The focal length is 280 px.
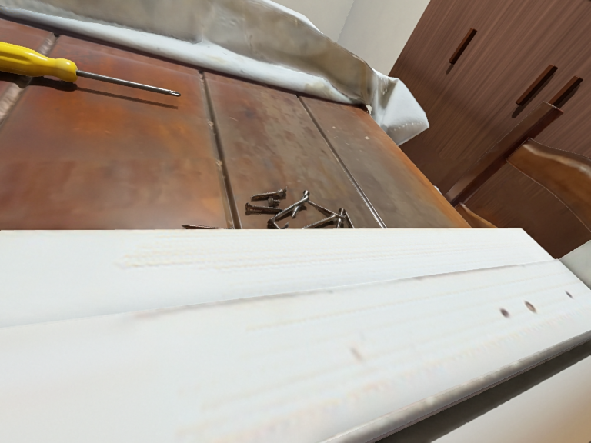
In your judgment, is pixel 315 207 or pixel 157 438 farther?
pixel 315 207

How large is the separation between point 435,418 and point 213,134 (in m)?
0.243

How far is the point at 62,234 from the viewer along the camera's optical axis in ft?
0.385

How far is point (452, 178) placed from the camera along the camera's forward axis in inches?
42.71

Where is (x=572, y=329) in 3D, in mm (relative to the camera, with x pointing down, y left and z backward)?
(72, -183, -184)

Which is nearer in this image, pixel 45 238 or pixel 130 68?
pixel 45 238

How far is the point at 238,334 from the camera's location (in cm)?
10.4

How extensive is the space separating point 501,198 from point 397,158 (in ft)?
2.647

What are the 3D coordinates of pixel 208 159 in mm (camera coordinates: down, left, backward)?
(-48, 67, -214)

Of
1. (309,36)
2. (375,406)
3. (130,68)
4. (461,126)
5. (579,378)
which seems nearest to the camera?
(375,406)

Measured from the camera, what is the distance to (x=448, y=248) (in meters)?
0.221

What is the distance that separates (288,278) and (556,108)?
70.9 cm

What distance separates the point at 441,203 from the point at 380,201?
95mm

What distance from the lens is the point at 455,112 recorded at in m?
1.079

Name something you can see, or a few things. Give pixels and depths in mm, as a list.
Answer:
- chair [539, 162]: 552 mm
- yellow handled screwdriver [23, 63]: 192 mm

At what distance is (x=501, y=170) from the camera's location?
93.6cm

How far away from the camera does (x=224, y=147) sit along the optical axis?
23.3 centimetres

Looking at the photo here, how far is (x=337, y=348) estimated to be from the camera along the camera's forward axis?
4.48 inches
